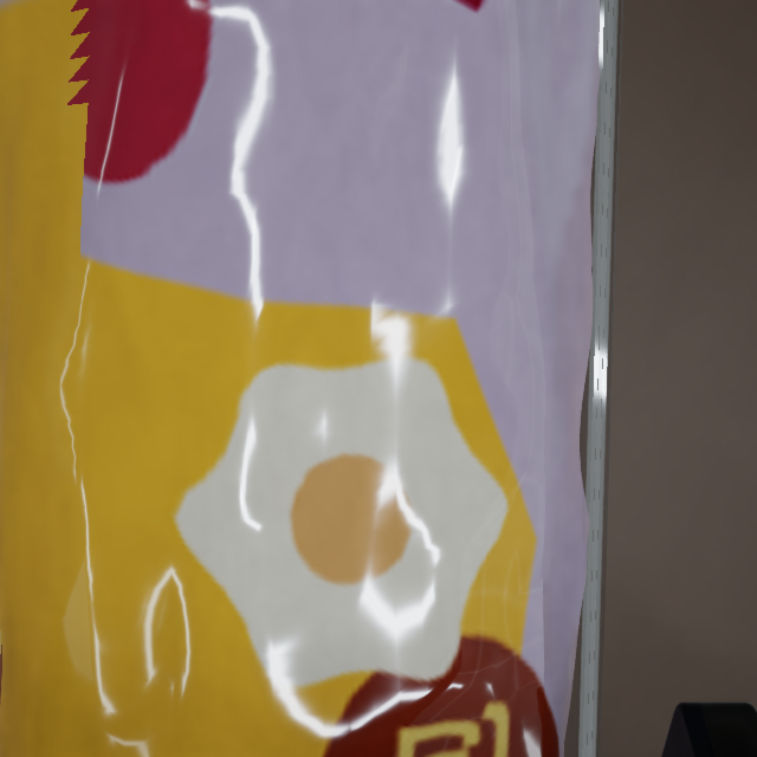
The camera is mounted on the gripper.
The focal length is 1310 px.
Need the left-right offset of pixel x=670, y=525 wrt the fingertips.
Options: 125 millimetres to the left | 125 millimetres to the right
125 millimetres to the right
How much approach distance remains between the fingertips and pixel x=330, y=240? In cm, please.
0.5 centimetres
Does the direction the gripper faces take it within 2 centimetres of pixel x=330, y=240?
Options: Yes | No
No
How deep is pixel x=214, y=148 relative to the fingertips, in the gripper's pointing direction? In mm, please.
8 millimetres
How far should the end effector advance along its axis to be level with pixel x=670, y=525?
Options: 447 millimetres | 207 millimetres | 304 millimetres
207 millimetres
